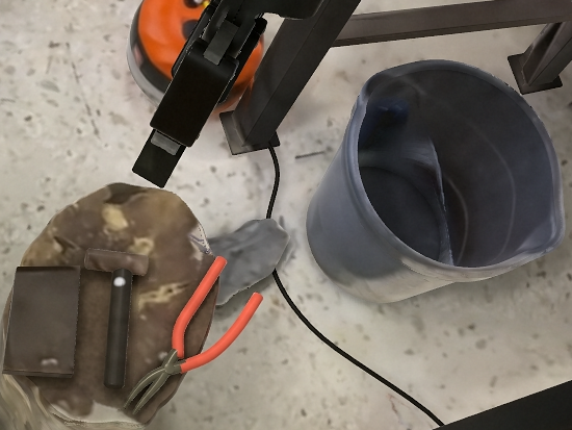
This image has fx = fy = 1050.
Looking at the grey bucket and the red handled pliers, the camera sits closer to the red handled pliers.
In the real world, the longest dimension of the dark brown block is about eleven centimetres.
To fit around the dark brown block, the fingers should spread seven centimetres.
Edge to edge, the grey bucket spans thirty-three centimetres.
The image puts the hammer at a depth of one hundred two centimetres.
